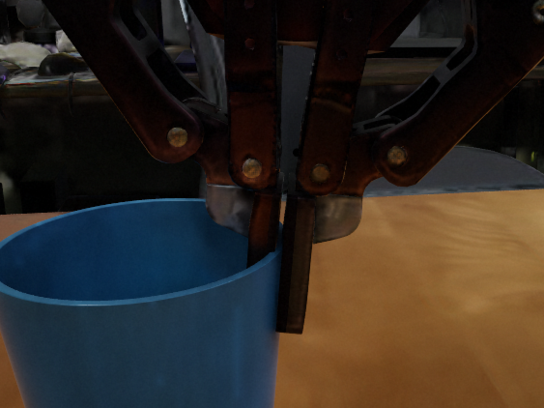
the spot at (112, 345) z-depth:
8.0 in.
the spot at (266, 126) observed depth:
8.3 in.
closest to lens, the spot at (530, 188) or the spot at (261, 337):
The spot at (261, 337).
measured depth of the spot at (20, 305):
8.1 in.
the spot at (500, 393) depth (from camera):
14.4 in.
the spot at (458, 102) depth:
8.1 in.
